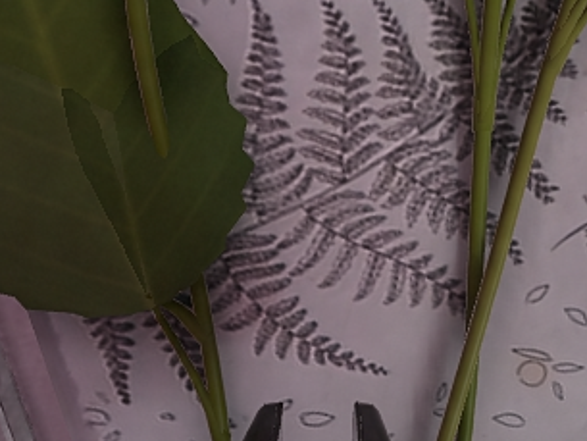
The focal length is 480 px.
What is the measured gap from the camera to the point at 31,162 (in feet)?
0.383

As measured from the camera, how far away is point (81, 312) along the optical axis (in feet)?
0.390

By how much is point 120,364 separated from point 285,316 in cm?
4.6

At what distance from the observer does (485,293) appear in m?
0.115

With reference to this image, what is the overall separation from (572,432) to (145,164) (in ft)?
0.432

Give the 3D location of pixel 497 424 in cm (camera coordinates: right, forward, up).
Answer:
(5.6, 12.9, -5.5)

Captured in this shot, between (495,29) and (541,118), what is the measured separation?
0.024 metres

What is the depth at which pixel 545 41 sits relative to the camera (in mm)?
113

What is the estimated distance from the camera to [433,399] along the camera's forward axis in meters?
0.130

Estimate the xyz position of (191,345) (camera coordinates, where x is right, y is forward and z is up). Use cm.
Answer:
(-2.6, 13.6, -3.2)

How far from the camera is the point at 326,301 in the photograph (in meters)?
0.130

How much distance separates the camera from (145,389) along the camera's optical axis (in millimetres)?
140

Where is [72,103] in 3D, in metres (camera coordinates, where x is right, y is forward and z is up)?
(-0.052, 0.121, 0.029)

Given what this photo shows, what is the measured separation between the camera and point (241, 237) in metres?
0.130

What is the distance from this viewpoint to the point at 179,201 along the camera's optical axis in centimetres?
12.2

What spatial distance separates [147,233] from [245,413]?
55 millimetres
